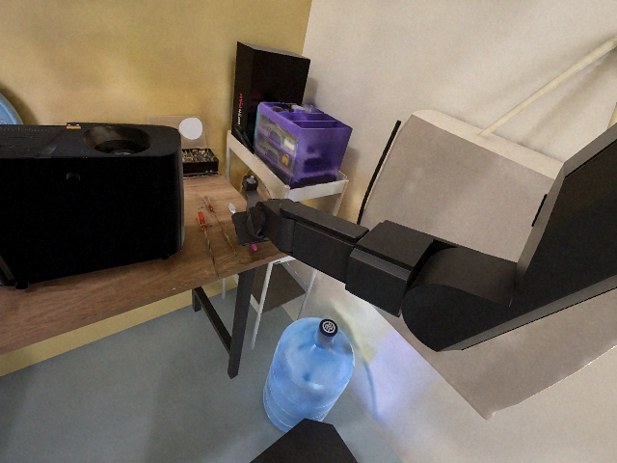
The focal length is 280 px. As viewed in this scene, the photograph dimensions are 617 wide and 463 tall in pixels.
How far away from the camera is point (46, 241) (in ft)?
1.349

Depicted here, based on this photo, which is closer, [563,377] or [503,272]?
[503,272]

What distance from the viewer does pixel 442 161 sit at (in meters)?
0.481

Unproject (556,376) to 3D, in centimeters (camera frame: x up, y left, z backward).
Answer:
(-22.2, -38.1, -42.4)

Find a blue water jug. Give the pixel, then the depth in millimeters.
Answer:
(307, 392), 797 millimeters

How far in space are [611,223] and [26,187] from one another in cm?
59.9

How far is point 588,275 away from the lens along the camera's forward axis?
8.30 inches

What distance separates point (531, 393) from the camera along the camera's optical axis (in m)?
0.458

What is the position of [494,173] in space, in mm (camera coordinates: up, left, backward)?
(90, -287, -428)

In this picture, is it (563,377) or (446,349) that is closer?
(446,349)

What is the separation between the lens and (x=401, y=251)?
1.123 feet

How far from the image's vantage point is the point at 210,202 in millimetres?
735

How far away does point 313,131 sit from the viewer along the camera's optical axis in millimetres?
668

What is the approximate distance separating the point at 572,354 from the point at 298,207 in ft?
1.498

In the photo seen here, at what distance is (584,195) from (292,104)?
71.5 cm

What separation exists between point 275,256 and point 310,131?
1.010ft

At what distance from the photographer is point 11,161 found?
13.12 inches

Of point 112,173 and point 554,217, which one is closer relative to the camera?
point 554,217
